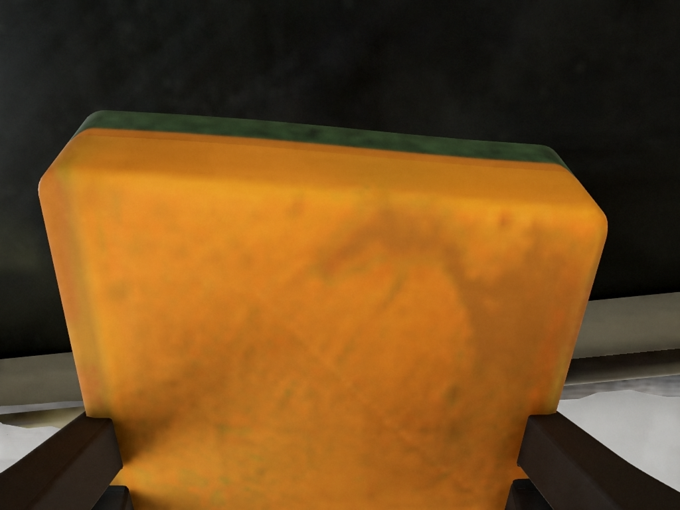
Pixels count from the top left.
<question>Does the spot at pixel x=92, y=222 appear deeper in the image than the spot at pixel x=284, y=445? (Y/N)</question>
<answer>N.</answer>
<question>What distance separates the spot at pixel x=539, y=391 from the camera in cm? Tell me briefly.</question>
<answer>9.4 cm from the camera.</answer>
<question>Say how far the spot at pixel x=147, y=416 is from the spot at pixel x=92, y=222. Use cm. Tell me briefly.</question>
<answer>3.2 cm or so.</answer>
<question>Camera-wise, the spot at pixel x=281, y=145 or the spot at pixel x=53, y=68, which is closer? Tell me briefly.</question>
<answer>The spot at pixel x=281, y=145, I think.</answer>
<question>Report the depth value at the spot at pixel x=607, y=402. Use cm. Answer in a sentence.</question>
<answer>The depth is 20.0 cm.</answer>
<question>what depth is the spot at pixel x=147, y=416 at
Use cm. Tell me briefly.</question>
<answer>About 9.4 cm.</answer>
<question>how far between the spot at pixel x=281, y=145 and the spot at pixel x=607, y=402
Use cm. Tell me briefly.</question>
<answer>About 15.7 cm apart.</answer>
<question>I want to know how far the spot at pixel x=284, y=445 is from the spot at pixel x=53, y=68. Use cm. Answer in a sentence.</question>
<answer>The distance is about 11.2 cm.</answer>
